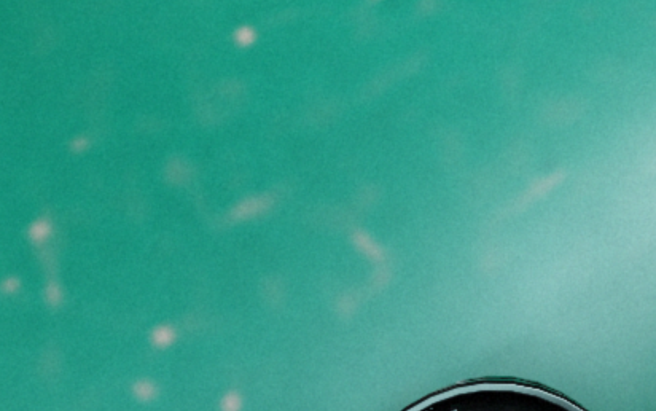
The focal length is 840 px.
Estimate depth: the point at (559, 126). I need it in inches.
about 5.7 in

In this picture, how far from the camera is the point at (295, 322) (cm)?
about 15.2 cm

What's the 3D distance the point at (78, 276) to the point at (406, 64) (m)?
about 0.069 m

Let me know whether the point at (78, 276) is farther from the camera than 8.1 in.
no

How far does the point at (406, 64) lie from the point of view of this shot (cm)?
about 15.4 cm

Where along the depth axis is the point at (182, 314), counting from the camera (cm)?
about 15.7 cm

